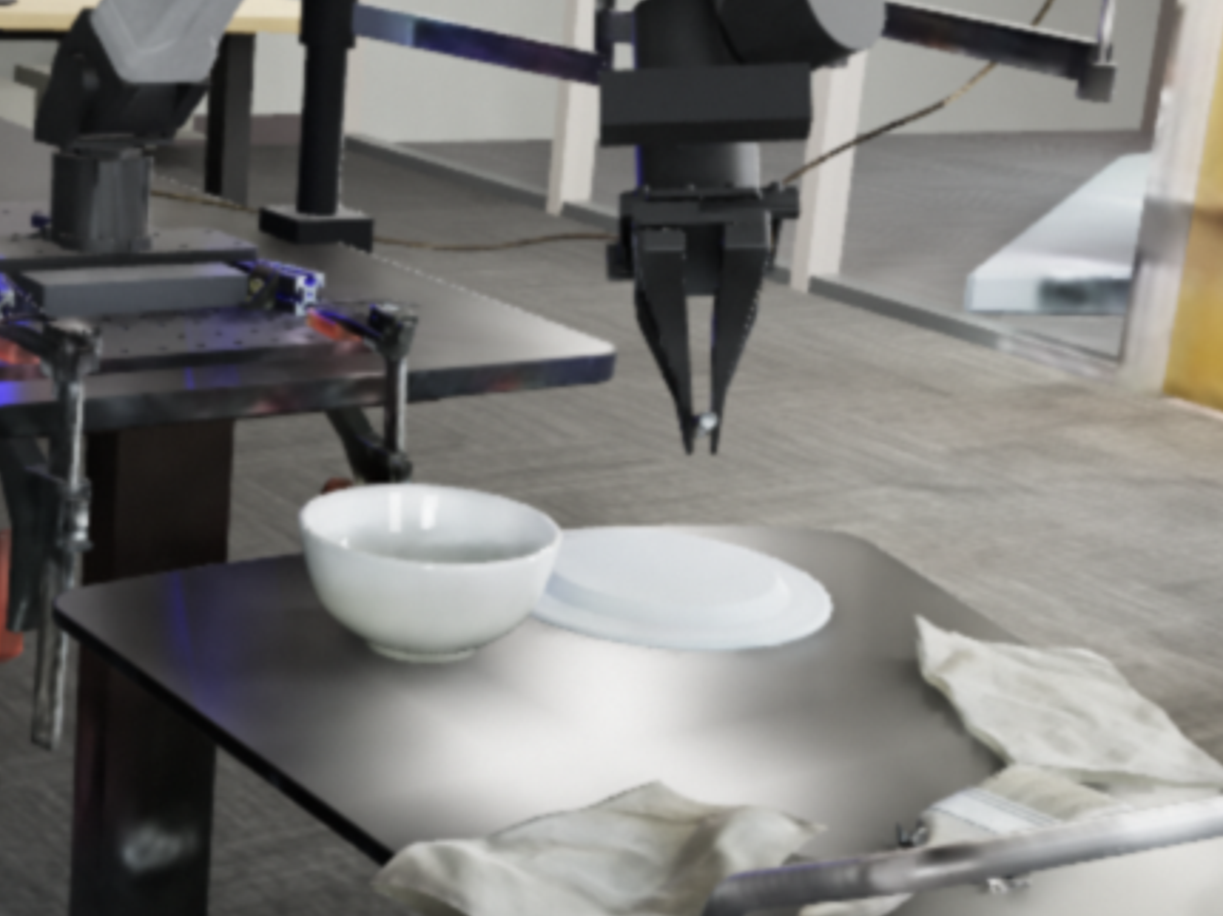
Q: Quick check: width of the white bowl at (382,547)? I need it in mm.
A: 120 mm
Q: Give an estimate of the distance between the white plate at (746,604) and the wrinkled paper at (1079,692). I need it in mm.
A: 179 mm
